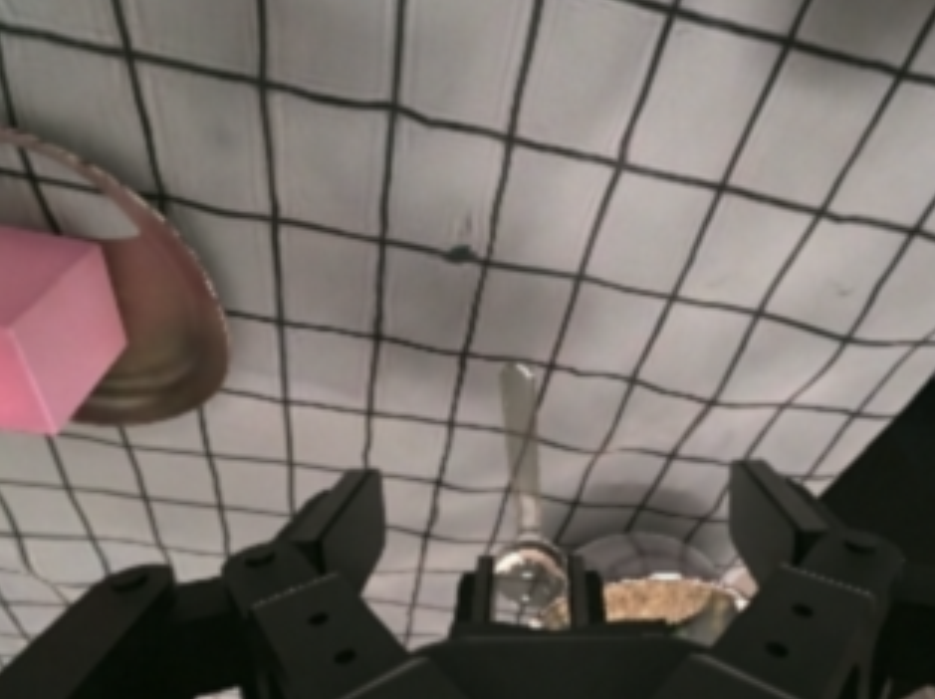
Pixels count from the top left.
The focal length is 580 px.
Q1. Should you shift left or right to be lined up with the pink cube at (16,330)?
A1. left

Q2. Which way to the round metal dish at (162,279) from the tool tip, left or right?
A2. left

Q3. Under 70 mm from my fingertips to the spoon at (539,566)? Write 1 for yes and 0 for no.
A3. 0

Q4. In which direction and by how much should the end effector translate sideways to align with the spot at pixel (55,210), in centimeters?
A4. 17.3 cm left

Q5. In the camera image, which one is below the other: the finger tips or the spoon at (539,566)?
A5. the spoon at (539,566)

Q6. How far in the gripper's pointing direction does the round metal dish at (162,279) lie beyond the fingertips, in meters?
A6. 0.082 m

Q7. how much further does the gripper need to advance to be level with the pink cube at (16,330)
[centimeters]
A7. 3.2 cm

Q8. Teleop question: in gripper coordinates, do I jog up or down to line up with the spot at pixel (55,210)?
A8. up

